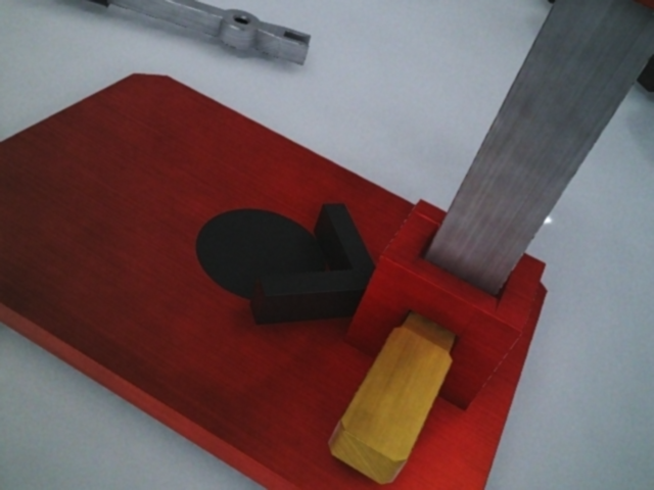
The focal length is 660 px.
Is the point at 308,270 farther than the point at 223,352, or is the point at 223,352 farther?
the point at 308,270

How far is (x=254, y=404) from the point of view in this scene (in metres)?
0.16

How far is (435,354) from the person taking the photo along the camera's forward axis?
0.16 m

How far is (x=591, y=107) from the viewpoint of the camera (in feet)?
0.42

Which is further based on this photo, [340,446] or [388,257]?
[388,257]

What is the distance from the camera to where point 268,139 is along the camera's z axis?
245 millimetres

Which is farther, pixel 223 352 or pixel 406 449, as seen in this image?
pixel 223 352

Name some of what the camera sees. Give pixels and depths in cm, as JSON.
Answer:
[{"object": "grey metallic bar", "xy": [523, 191], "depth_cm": 14.5}, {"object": "lever", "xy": [217, 19], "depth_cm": 30.4}, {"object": "wedge", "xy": [365, 432], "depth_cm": 13.7}]

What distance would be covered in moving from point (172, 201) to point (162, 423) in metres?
0.07

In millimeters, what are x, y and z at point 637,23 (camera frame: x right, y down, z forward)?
(55, -39, 118)

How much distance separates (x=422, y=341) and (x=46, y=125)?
0.470 feet

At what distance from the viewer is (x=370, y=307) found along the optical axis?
0.567 ft

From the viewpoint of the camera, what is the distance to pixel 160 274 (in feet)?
0.60

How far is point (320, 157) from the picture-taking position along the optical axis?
246 mm

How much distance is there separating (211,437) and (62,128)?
121 millimetres

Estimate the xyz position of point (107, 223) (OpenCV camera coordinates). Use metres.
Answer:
(-0.064, -0.006, 0.193)

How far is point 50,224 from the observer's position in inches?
7.35

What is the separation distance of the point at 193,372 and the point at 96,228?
0.183ft
